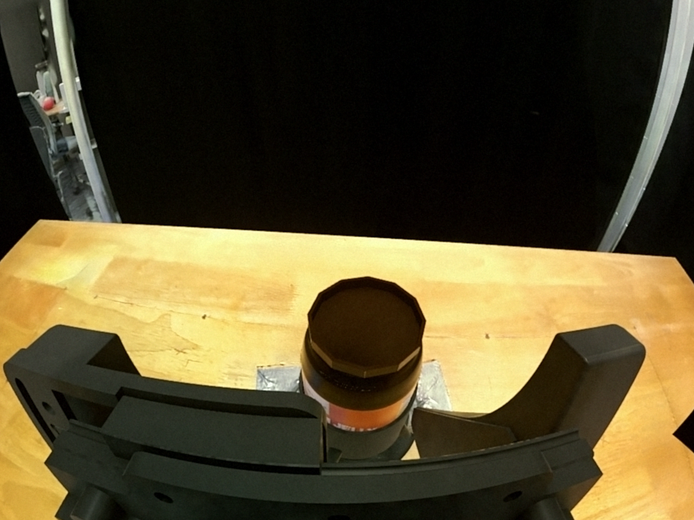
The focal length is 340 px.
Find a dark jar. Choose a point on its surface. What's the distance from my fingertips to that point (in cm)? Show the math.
Where the fingertips would meet: at (336, 417), depth ≈ 14.7 cm
Dark jar: at (366, 357), depth ≈ 15.6 cm
Ahead = object depth - fingertip depth = 15.6 - 14.7 = 0.9 cm
Right of the fingertips ≈ 1.5 cm
Down from the fingertips ≈ -2.8 cm
Straight-line distance = sqrt(ahead^2 + right^2 + down^2) = sqrt(0.9^2 + 1.5^2 + (-2.8)^2) = 3.3 cm
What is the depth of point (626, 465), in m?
0.175
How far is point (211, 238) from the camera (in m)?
0.431
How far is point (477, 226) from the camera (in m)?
0.706
